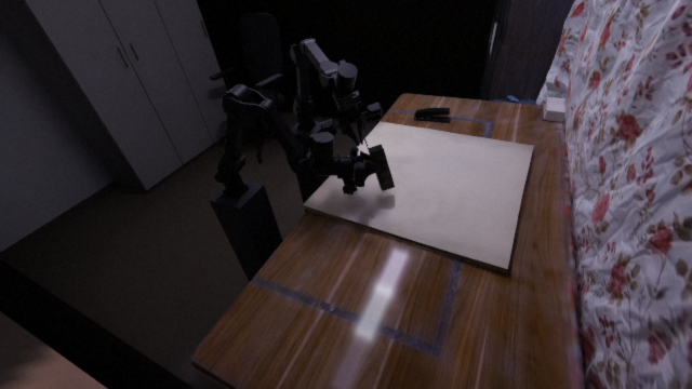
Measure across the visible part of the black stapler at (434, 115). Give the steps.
Actual size ≈ 14.0 cm
Endpoints: (414, 115), (447, 115)
Size in the image = 447 - 414 = 33 px
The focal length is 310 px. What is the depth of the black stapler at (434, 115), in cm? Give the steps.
Depth = focal length × actual size / size in the image = 310 × 14.0 / 33 = 131.5 cm
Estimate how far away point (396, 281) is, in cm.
78.3
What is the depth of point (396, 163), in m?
1.146
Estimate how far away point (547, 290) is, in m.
0.726
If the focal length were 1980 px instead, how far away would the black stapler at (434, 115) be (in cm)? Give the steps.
Depth = focal length × actual size / size in the image = 1980 × 14.0 / 33 = 840.0 cm
